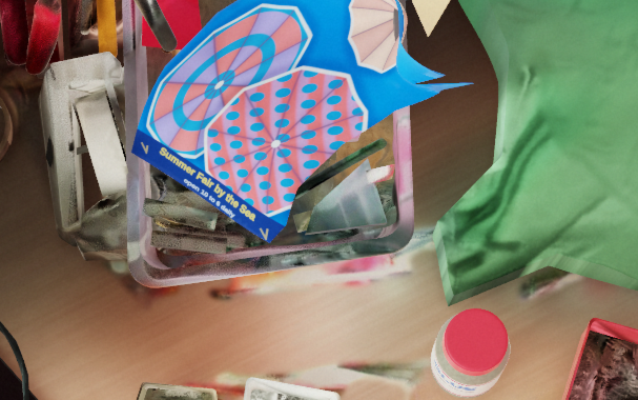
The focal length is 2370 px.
How far off is the blue patterned cardboard near (280, 99) from whoever took this picture? Use a full sentence.
Answer: The blue patterned cardboard near (280, 99) sits 1.99 m from the camera.
Is the jar near (456, 359) nearer than 3.9 m to the camera or not? Write 1 for yes and 0 for no.
Answer: 1
The long grey utensil near (149, 2) — depth? Use a full sentence.
Answer: The camera sees the long grey utensil near (149, 2) at a depth of 1.96 m.
